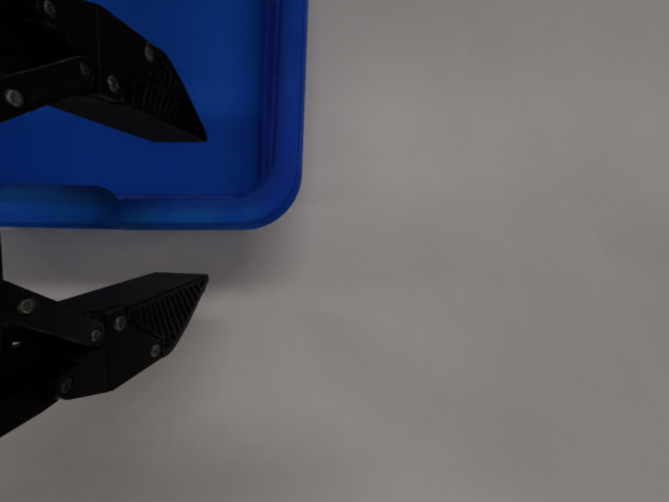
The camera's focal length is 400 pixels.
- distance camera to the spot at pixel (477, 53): 268 mm
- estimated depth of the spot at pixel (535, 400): 253 mm
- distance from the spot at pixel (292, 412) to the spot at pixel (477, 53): 263 mm
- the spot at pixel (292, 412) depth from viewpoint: 242 mm
